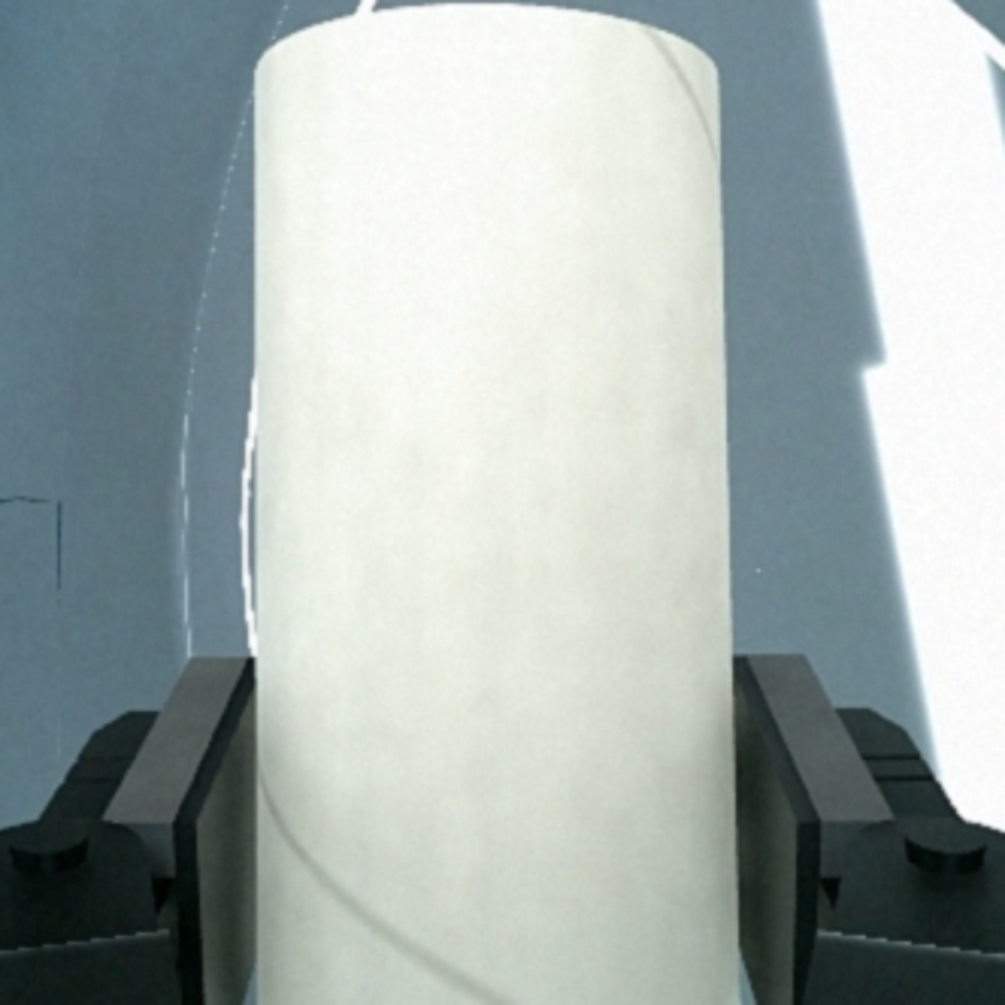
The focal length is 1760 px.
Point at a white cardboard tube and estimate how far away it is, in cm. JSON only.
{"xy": [552, 410], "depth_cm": 12.8}
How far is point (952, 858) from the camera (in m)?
0.108
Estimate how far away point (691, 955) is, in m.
0.132
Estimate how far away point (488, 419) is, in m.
0.127
